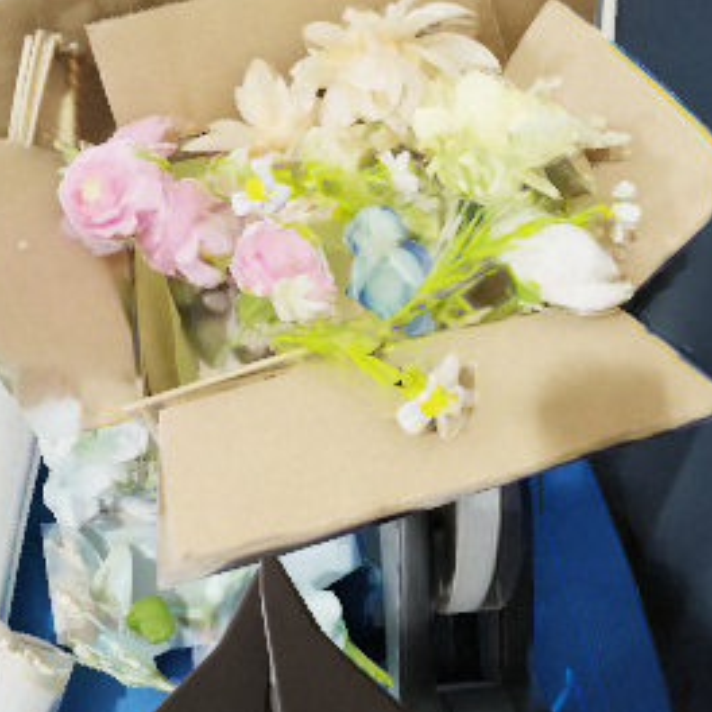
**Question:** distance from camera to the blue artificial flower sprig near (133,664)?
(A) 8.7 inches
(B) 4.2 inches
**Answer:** A

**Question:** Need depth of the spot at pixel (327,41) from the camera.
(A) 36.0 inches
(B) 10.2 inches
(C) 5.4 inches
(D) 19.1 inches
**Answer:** B

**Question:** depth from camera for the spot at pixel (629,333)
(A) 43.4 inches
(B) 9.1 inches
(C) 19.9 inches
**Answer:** B

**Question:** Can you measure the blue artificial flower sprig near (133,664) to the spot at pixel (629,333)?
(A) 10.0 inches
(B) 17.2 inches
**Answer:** A

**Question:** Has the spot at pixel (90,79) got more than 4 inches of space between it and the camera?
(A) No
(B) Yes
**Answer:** B

